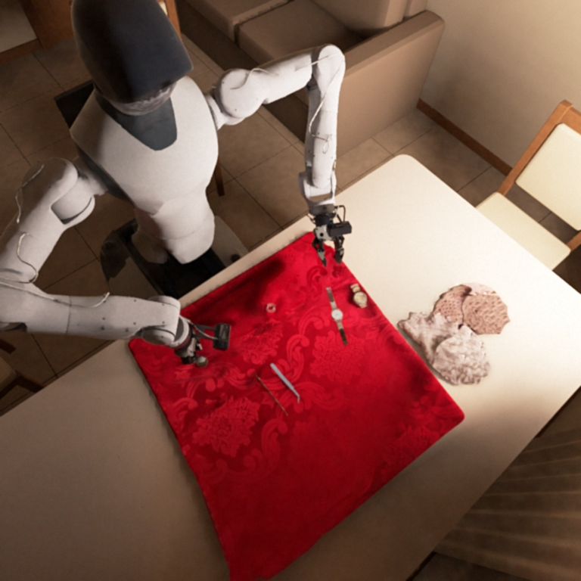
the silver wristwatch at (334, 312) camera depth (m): 1.36
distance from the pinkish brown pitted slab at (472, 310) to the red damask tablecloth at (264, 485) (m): 0.83
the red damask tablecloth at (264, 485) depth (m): 1.14
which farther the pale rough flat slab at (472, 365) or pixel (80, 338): pixel (80, 338)
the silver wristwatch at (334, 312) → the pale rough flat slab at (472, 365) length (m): 0.45
